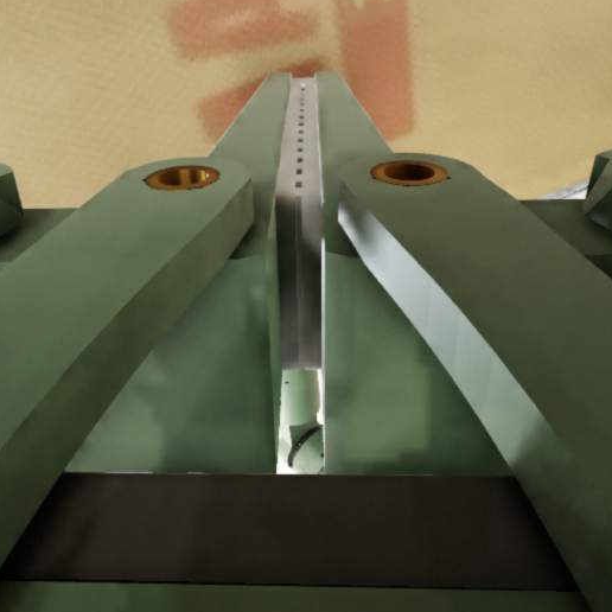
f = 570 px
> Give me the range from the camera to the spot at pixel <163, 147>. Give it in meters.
0.120 m
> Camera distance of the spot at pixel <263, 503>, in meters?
0.024 m
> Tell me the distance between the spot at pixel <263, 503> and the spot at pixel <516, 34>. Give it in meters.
0.139 m
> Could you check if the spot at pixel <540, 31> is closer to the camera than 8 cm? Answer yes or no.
no
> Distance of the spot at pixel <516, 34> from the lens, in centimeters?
13.2 cm
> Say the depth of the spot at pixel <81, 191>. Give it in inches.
4.7 in
